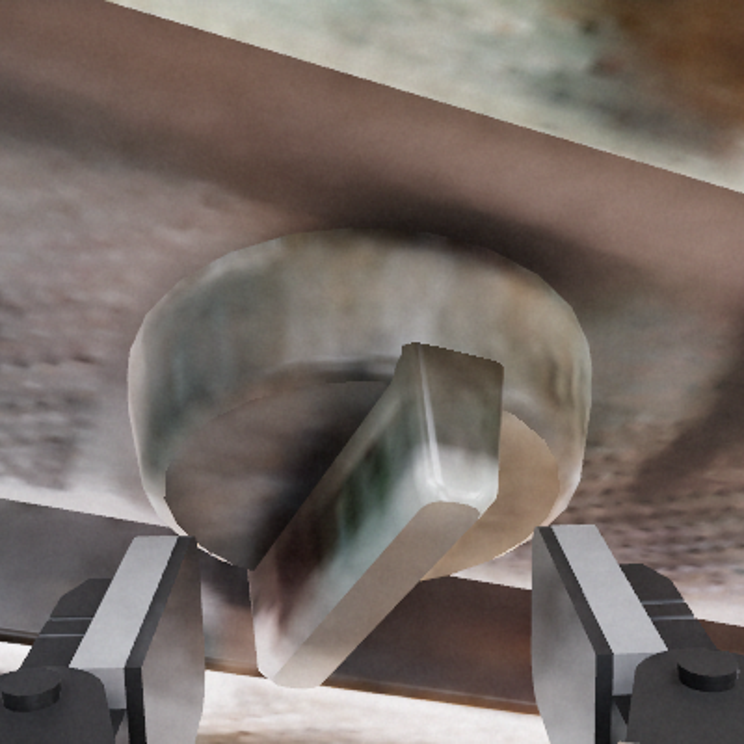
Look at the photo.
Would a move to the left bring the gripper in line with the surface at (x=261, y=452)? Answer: Yep
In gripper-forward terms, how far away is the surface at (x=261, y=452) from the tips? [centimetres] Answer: 1.7 cm
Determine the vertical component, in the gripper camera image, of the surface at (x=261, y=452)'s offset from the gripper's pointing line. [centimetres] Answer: Up by 1.6 cm
